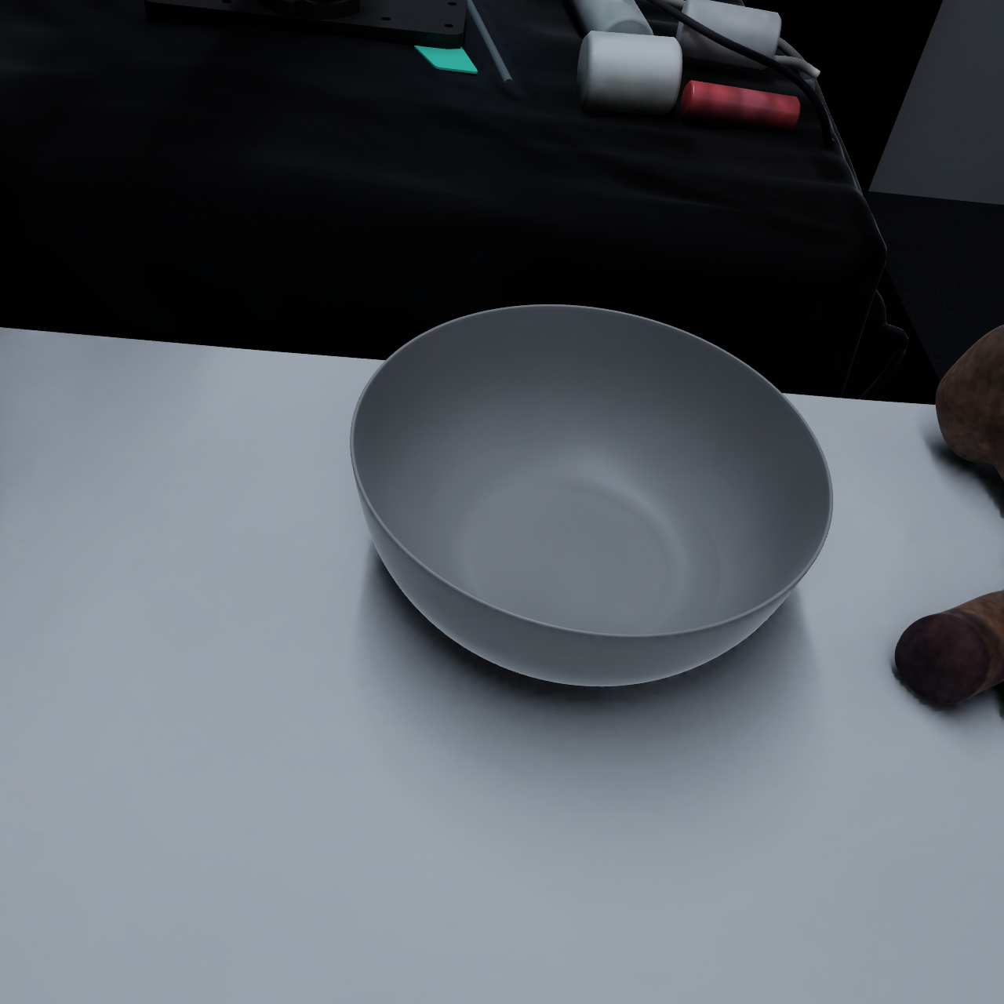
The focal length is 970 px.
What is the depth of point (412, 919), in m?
0.291
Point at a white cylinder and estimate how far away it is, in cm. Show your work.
Pixel: (642, 70)
Edge pixels: (577, 69), (681, 77)
Size in pixels = √((681 - 577)² + (77 - 69)²) = 104 px
Real size ≈ 6.3 cm
Distance from the camera = focal length × real size / size in pixels = 970 × 6.3 / 104 = 58.8 cm
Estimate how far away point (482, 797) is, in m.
0.321
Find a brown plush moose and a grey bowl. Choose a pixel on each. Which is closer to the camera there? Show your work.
Brown plush moose: pixel (969, 645), depth ≈ 34.2 cm
Grey bowl: pixel (640, 439), depth ≈ 42.4 cm
Depths: 34.2 < 42.4
Answer: brown plush moose
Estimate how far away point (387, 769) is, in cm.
32.4
